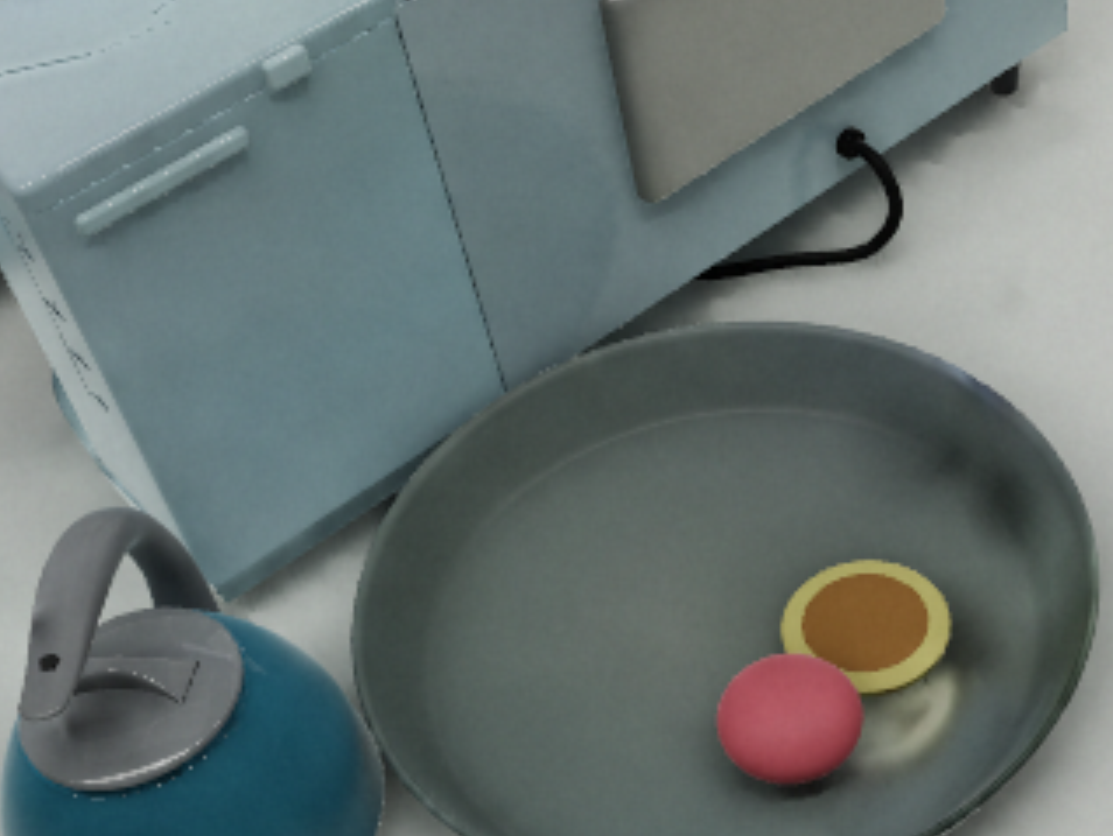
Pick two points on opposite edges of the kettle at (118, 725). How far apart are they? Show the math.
True size: about 6.9 cm
Edges: (69, 786), (209, 615)
Size in the image = sqrt((209 - 69)^2 + (786 - 615)^2) = 221 px
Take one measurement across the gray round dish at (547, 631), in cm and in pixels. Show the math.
True size: about 25.6 cm
Edges: (353, 615), (1099, 615)
Size in the image = 1099 - 353 = 746 px
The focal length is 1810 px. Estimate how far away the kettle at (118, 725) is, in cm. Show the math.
Distance from the camera = focal length * true size / size in the image = 1810 * 6.9 / 221 = 56.5 cm
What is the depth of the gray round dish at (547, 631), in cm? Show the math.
Distance from the camera = focal length * true size / size in the image = 1810 * 25.6 / 746 = 62.1 cm
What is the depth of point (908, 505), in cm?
66.8
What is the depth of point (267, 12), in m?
0.57
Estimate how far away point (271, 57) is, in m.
0.56
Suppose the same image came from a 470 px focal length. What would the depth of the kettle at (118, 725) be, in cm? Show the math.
Distance from the camera = focal length * true size / size in the image = 470 * 6.9 / 221 = 14.7 cm
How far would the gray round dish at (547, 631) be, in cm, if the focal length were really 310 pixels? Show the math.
Distance from the camera = focal length * true size / size in the image = 310 * 25.6 / 746 = 10.6 cm
